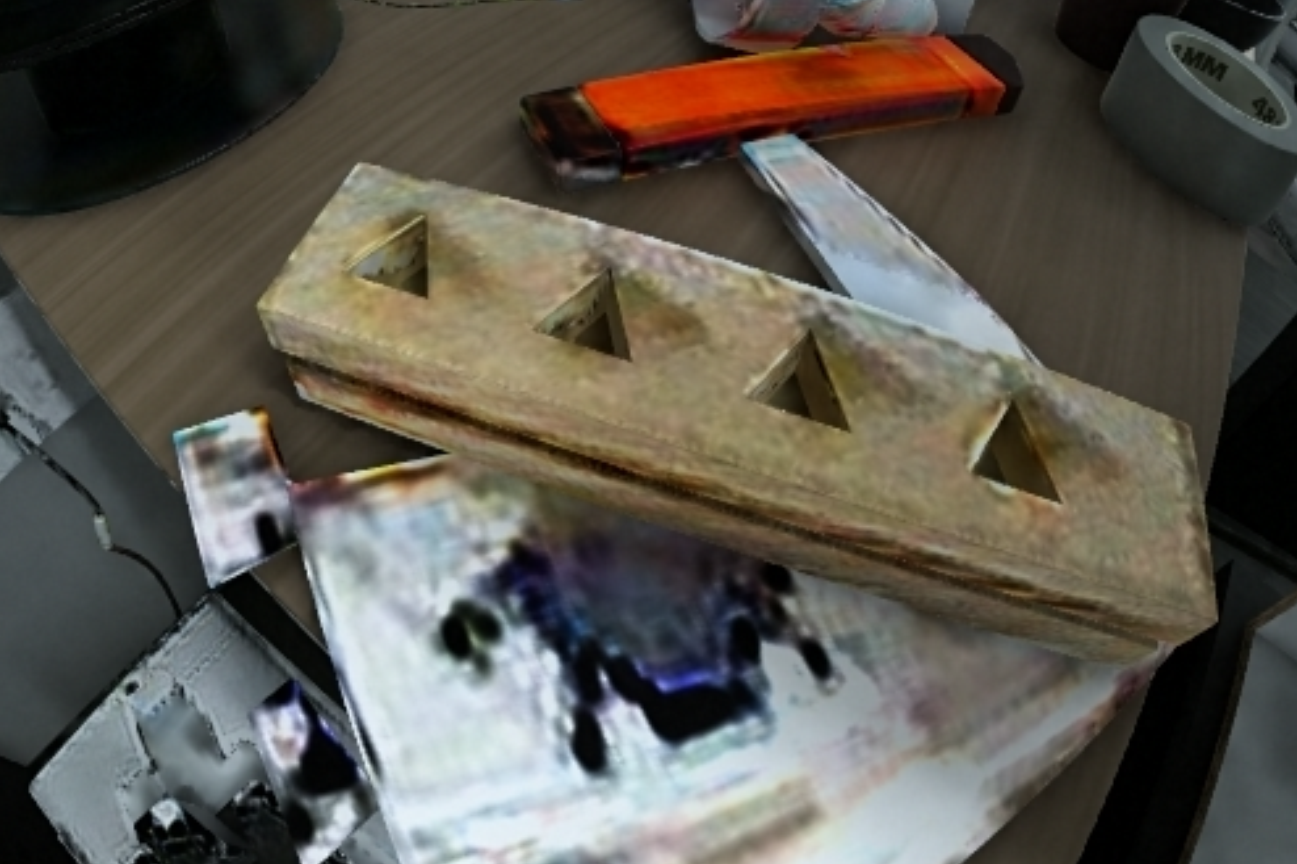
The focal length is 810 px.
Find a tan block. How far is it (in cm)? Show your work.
Pixel: (497, 321)
Opposite edges: (710, 543), (797, 281)
Apparent size = √((797 - 710)² + (543 - 281)²) = 276 px
Actual size ≈ 6.4 cm
Distance from the camera = focal length · actual size / apparent size = 810 · 6.4 / 276 = 18.8 cm
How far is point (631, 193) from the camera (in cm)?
26.8
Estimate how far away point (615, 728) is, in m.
0.16
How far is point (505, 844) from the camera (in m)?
0.15
